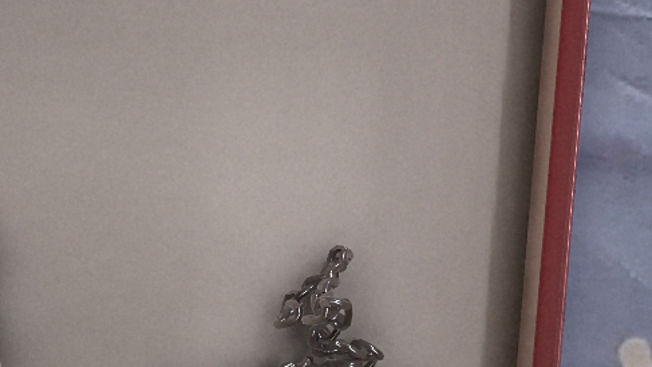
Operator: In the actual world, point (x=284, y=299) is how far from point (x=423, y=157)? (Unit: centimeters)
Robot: 4.3 centimeters
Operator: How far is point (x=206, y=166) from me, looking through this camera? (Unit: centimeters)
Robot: 20.9 centimeters
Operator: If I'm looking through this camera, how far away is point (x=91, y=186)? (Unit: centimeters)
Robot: 20.9 centimeters
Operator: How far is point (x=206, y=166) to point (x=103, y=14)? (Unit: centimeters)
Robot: 4.0 centimeters
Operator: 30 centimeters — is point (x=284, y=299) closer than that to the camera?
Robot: yep
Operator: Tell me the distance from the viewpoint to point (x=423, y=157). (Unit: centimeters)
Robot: 20.8 centimeters
